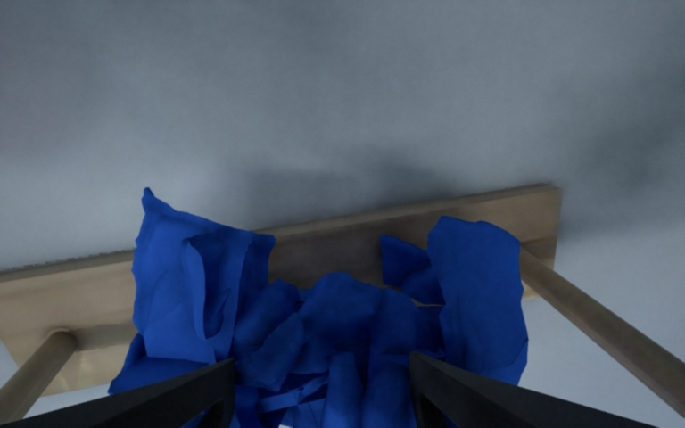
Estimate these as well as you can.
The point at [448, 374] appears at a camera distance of 7.6 cm.
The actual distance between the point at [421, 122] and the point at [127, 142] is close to 16.3 cm.
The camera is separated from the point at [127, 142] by 16.6 cm.
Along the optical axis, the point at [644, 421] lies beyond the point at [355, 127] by 13.3 cm.
